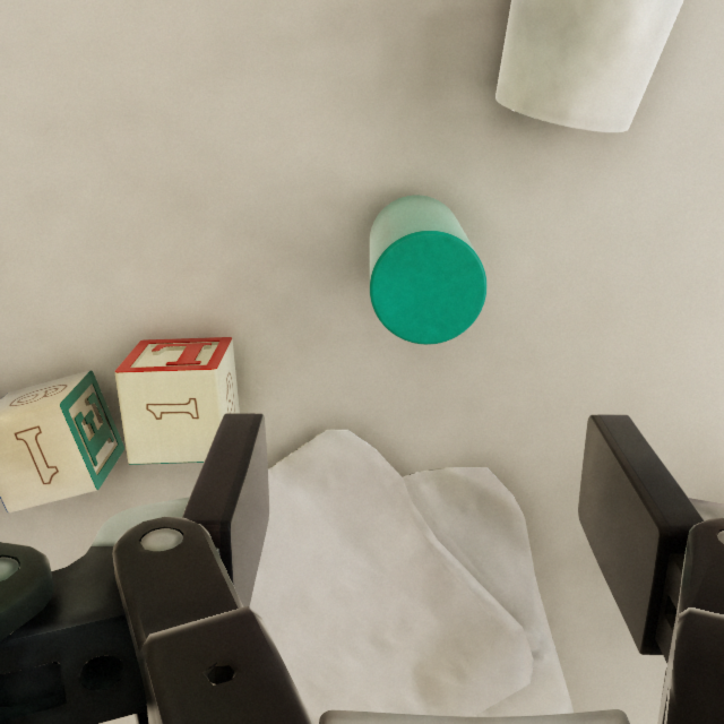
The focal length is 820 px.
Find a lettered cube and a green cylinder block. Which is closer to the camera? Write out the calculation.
Lettered cube: pixel (39, 436), depth ≈ 24.4 cm
Green cylinder block: pixel (442, 300), depth ≈ 19.8 cm
Compare the depths: 19.8 < 24.4
Closer to the camera: green cylinder block
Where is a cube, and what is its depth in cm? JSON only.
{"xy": [165, 413], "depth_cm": 24.1}
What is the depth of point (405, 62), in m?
0.237
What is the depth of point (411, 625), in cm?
29.4
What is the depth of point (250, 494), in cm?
12.7
